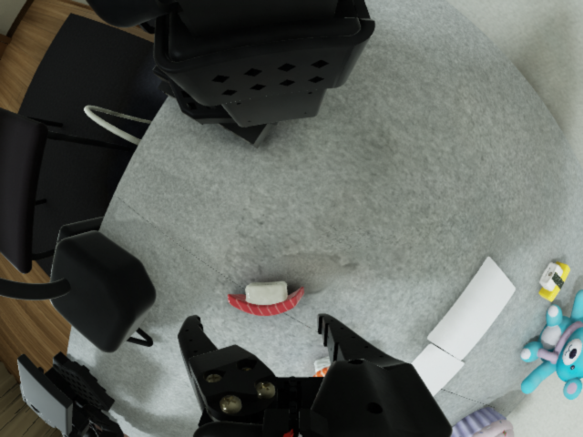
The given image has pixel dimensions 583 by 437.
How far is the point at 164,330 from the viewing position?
7.19 inches

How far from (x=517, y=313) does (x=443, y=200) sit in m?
0.165

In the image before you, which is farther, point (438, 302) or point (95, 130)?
point (95, 130)

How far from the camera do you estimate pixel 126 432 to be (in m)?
0.208

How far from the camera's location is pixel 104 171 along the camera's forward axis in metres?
0.866

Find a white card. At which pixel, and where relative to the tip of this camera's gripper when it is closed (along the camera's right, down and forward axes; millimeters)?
(476, 299), offset (161, 14, 36)

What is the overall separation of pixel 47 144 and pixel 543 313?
1696 mm

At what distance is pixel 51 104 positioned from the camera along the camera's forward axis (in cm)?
81.5

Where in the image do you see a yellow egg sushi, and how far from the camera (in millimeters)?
(557, 271), 159 millimeters

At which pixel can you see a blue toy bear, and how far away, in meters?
(556, 333), 0.162 meters

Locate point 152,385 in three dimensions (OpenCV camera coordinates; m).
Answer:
(-0.135, 0.163, 0.192)

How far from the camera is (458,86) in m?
0.156

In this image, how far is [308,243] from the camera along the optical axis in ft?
0.566

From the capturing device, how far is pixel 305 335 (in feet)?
0.597

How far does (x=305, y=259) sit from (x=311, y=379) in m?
0.109

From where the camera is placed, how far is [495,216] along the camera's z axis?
17.0 centimetres

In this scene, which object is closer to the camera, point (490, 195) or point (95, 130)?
point (490, 195)

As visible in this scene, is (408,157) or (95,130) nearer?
(408,157)

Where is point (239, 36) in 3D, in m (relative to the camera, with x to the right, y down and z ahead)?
(-0.011, -0.040, 0.046)

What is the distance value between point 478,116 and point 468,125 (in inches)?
0.59

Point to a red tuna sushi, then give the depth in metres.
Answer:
[253, 301], 0.158 metres
